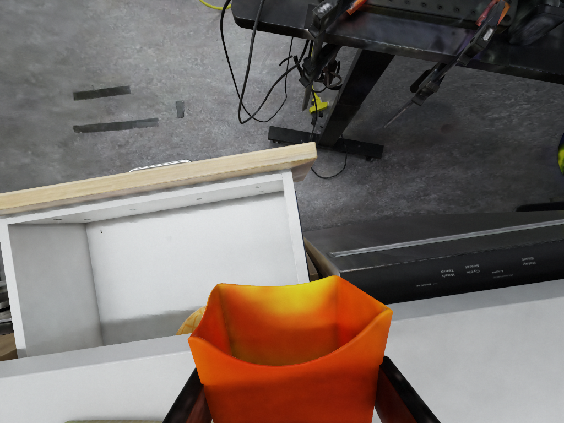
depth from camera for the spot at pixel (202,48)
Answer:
about 105.9 cm
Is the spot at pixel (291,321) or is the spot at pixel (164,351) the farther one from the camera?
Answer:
the spot at pixel (164,351)
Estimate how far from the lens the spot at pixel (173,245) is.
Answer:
about 33.1 cm
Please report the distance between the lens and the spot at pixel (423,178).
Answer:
about 103.1 cm
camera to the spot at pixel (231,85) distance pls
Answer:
about 105.4 cm
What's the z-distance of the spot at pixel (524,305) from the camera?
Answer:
about 16.3 cm
